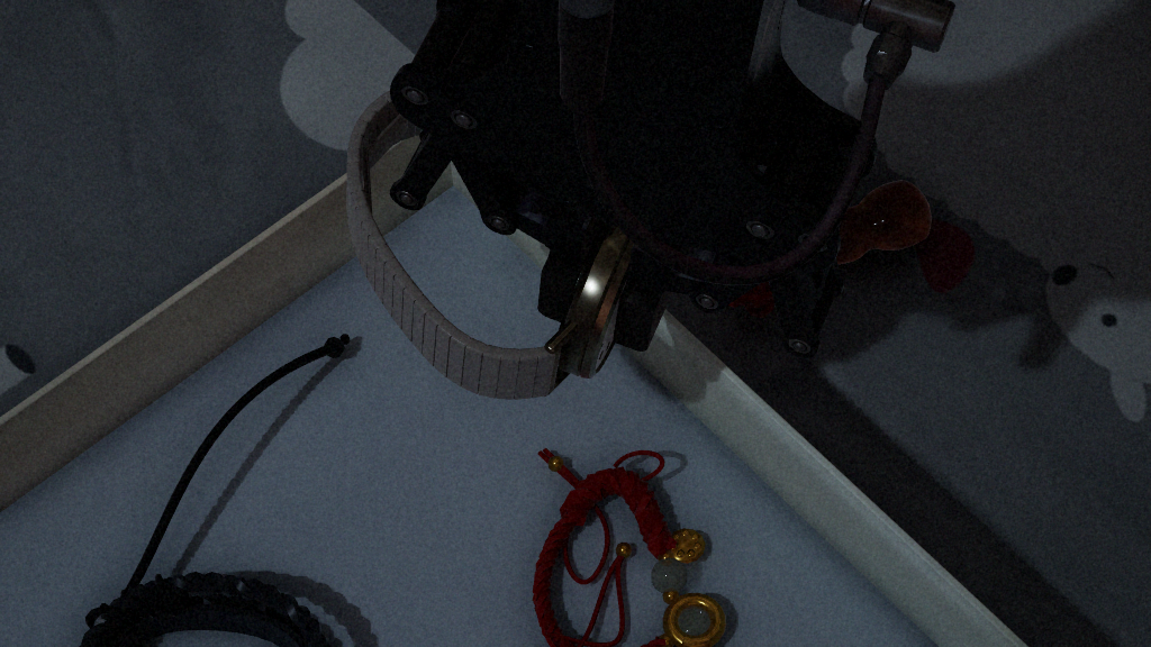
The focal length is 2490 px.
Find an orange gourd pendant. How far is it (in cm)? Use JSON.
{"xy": [905, 208], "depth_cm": 61.4}
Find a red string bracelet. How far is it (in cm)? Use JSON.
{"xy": [695, 621], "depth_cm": 56.2}
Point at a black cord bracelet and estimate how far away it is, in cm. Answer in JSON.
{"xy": [332, 343], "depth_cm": 60.2}
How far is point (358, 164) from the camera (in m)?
0.525
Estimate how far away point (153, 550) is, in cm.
56.8
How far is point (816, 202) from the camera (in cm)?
46.2
